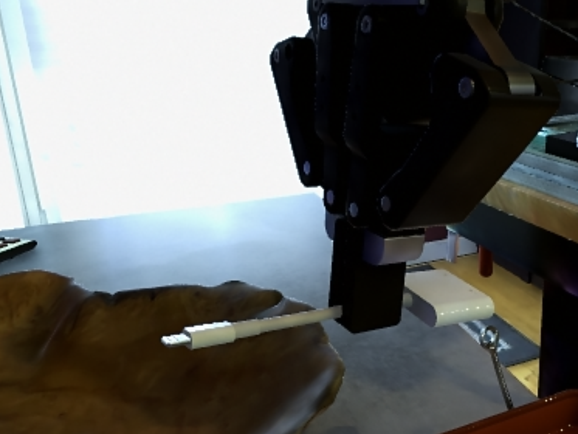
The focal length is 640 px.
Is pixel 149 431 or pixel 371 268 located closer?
pixel 371 268

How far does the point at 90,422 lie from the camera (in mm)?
354

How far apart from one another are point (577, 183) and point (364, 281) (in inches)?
18.15

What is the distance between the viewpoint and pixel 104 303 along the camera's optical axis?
403 mm

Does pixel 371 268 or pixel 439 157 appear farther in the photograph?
pixel 371 268

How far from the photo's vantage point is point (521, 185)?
26.17 inches

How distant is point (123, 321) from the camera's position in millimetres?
395

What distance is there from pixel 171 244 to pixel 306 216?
0.458 ft

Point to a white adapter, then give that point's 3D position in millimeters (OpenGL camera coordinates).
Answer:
(443, 303), at (55, -31, -224)

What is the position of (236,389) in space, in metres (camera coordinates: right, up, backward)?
(-0.025, -0.087, -0.335)

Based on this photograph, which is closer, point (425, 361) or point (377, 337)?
point (425, 361)

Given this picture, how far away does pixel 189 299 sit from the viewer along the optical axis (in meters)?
0.403

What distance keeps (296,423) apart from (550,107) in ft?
0.559

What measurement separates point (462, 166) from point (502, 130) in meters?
0.015

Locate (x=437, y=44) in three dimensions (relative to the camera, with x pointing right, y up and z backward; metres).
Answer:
(0.040, 0.046, -0.169)

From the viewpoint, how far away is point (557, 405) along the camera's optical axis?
0.260 meters

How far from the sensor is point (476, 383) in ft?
1.190

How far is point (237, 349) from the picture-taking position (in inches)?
13.90
